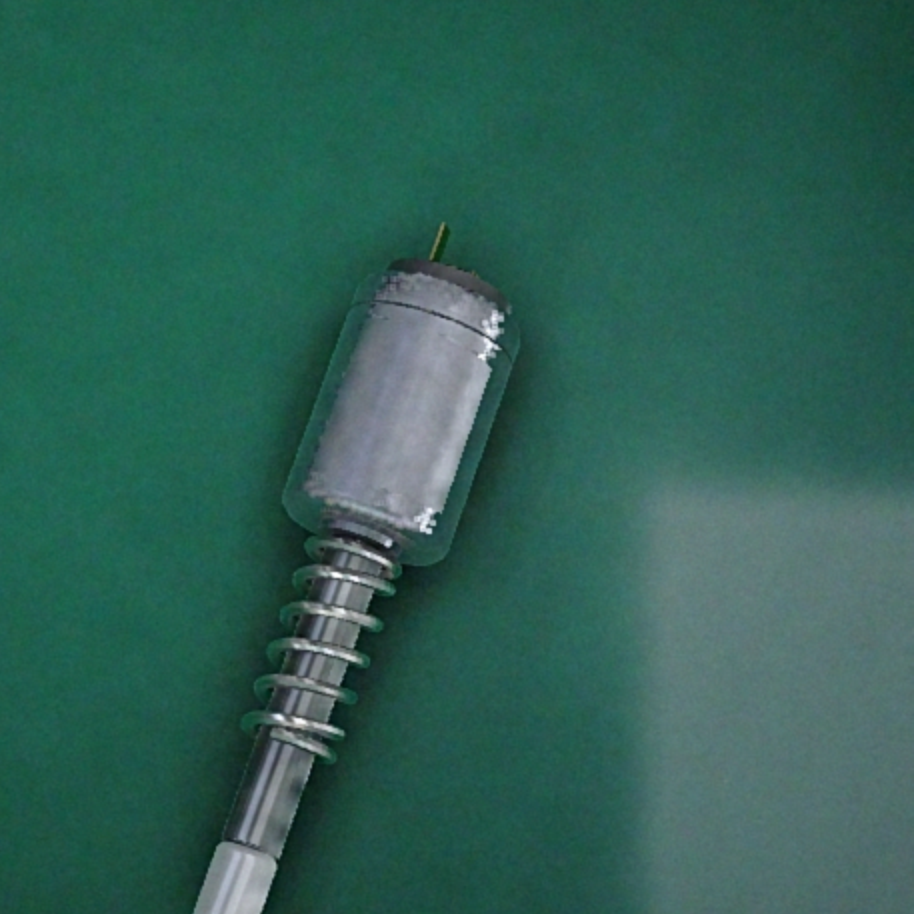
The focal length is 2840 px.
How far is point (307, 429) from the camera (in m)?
0.340
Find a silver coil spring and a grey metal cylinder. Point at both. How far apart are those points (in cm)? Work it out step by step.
Silver coil spring: pixel (375, 623), depth ~ 33.4 cm
Grey metal cylinder: pixel (413, 441), depth ~ 33.2 cm
Offset in the image plane ~ 2.2 cm
Depth offset = 33.4 - 33.2 = 0.2 cm
Straight-line distance = sqrt(offset in the image plane**2 + depth offset**2) = sqrt(2.2**2 + 0.2**2) = 2.2 cm
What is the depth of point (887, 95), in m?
0.363
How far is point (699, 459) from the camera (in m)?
0.352
